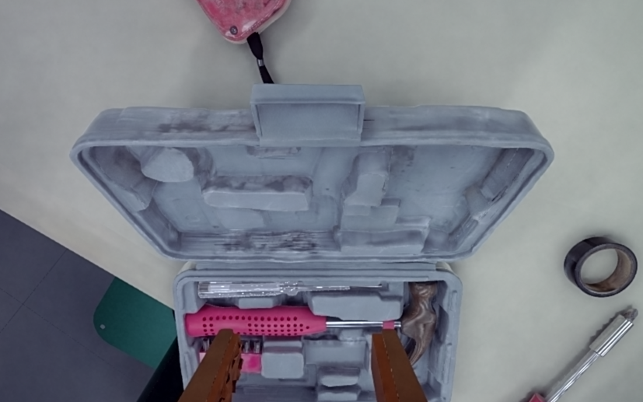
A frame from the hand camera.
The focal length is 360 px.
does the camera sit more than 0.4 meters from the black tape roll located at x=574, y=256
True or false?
False
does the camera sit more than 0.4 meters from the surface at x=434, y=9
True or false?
False
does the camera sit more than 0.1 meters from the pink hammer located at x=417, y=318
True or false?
True
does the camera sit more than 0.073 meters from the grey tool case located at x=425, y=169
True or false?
True
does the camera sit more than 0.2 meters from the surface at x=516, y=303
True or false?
True
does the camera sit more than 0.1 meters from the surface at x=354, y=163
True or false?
True
